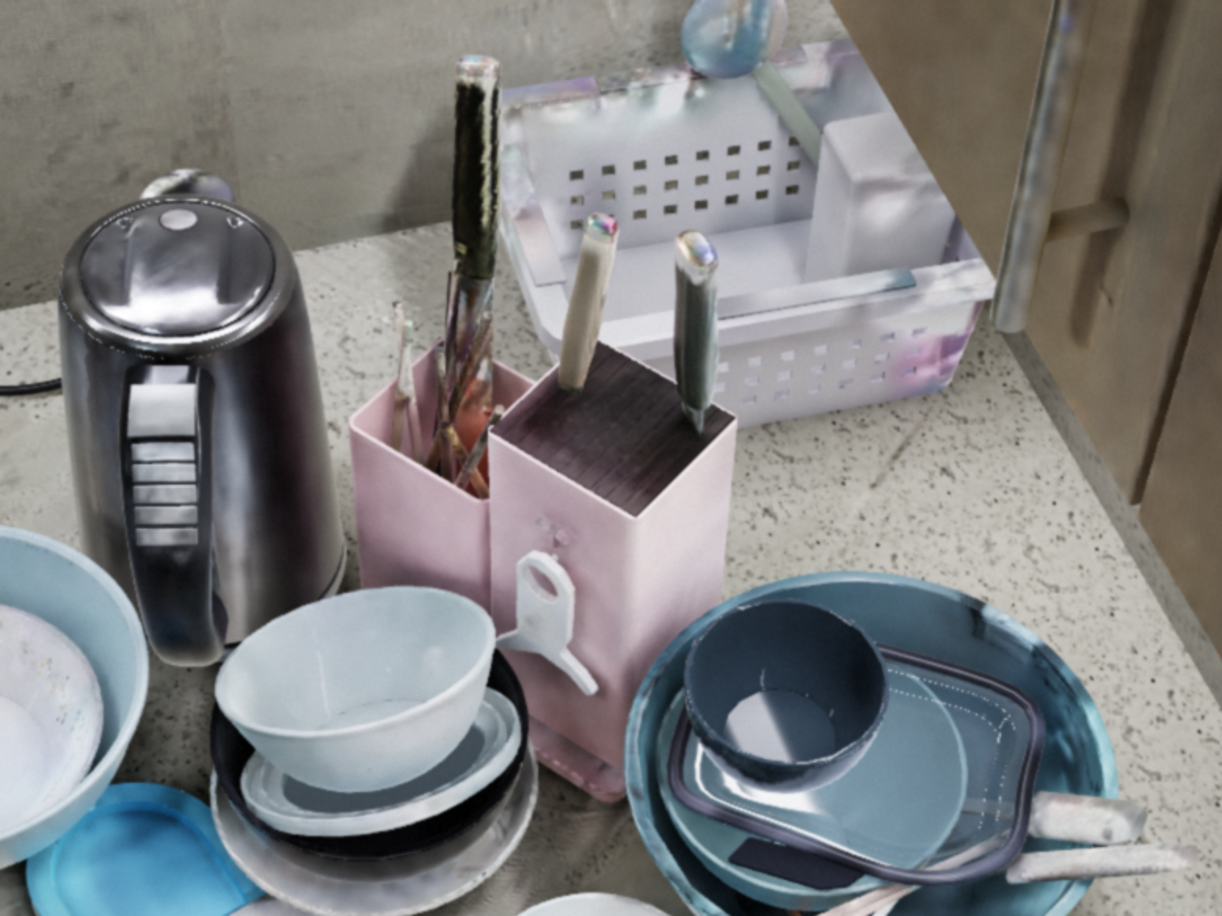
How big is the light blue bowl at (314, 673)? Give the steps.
Actual size ≈ 14.4 cm
Edges: (215, 689), (484, 689)
Apparent size = 484 − 215 = 269 px
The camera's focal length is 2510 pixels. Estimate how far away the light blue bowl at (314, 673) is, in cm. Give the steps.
Distance from the camera = focal length × actual size / apparent size = 2510 × 14.4 / 269 = 134.4 cm
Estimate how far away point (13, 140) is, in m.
1.53
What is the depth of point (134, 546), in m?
1.29
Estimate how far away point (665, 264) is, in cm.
169.1
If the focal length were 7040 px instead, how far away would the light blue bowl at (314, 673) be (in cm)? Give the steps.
Distance from the camera = focal length × actual size / apparent size = 7040 × 14.4 / 269 = 376.9 cm
